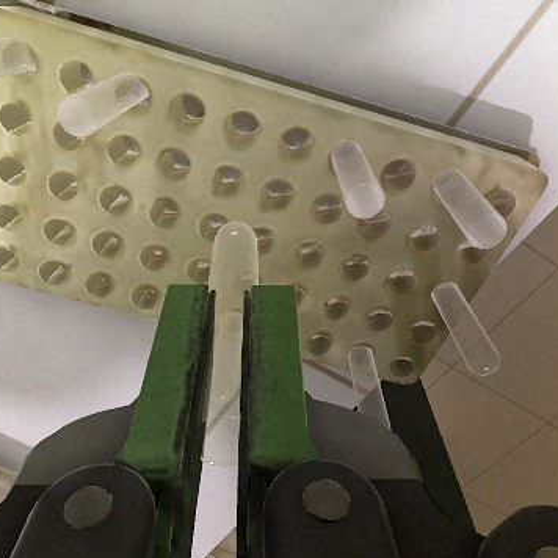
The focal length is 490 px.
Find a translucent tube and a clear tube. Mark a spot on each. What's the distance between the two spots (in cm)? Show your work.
Translucent tube: at (124, 93), depth ≈ 15.9 cm
Clear tube: at (356, 179), depth ≈ 14.3 cm
Difference across the image ≈ 7.9 cm
Depth difference = 15.9 − 14.3 = 1.6 cm
Distance = √(difference across the image² + depth difference²) = √(7.9² + 1.6²) = 8.1 cm
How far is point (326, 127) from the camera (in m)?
0.182
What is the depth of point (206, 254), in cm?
21.1
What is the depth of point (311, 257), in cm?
21.9
